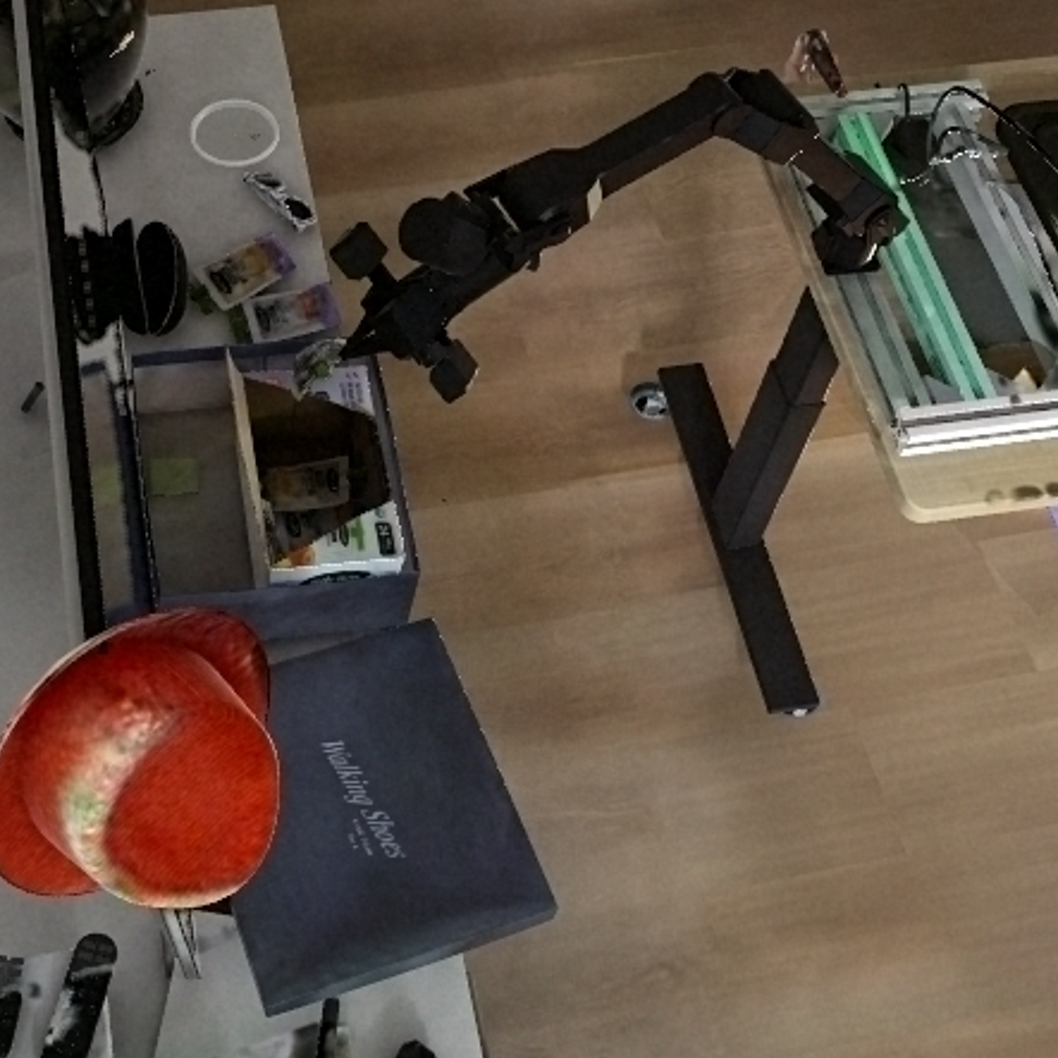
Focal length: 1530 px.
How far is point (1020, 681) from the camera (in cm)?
230.7
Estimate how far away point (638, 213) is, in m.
2.77
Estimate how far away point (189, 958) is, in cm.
135.2
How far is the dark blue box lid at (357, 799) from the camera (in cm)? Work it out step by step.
Actual size ≈ 31.7 cm
Edge pixels: (308, 652), (414, 969)
Apparent size = sqrt((414 - 308)^2 + (969 - 652)^2) = 334 px
Distance from the camera = focal length * actual size / apparent size = 1530 * 31.7 / 334 = 145.2 cm
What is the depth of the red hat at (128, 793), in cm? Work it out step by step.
Actual size ≈ 17.7 cm
Edge pixels: (128, 621), (128, 902)
Apparent size = 902 - 621 = 281 px
Distance from the camera = focal length * actual size / apparent size = 1530 * 17.7 / 281 = 96.4 cm
